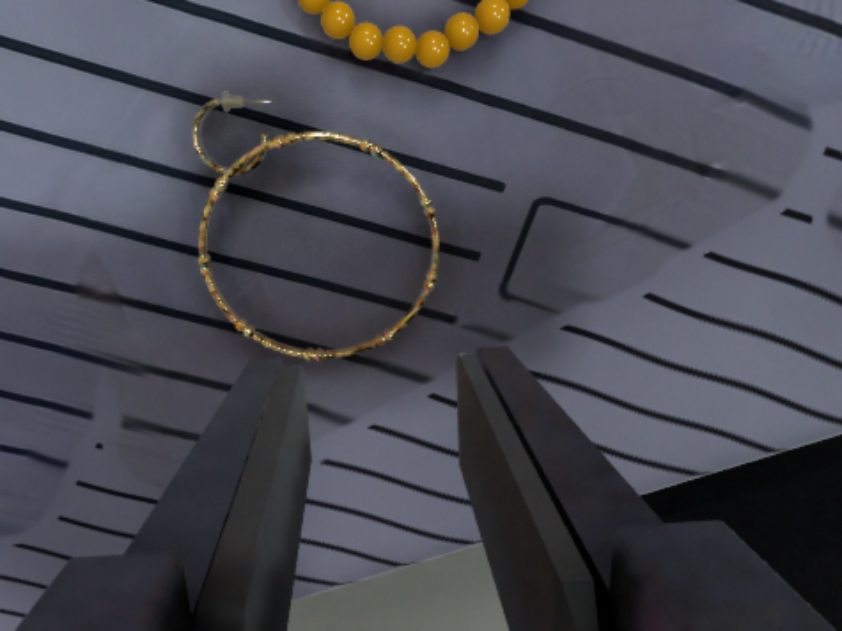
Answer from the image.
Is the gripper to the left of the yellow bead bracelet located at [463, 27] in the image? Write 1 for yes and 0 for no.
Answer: 1
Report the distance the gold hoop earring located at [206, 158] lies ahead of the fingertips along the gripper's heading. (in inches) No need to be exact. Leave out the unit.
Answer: 3
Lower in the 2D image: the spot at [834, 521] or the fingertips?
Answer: the spot at [834, 521]
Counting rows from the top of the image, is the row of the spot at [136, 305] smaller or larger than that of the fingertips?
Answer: smaller
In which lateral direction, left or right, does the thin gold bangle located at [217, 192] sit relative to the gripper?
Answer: left
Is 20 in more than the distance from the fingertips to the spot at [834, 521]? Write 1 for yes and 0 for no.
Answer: 1
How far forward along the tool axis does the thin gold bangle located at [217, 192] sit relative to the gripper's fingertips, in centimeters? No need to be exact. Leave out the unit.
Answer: 7
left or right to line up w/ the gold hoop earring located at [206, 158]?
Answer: left
